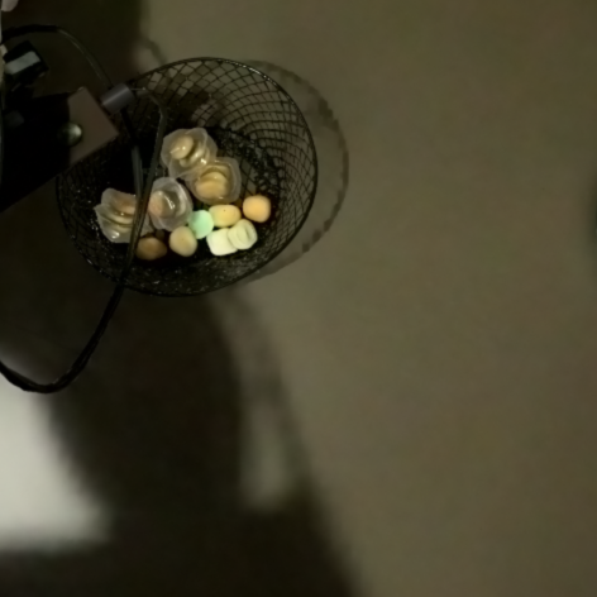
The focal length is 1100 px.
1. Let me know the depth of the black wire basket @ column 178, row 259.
roughly 93 centimeters
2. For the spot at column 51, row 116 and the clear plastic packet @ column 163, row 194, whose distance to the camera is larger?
the clear plastic packet @ column 163, row 194
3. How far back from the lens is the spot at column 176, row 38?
roughly 95 centimeters
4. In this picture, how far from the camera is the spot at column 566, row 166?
roughly 98 centimeters
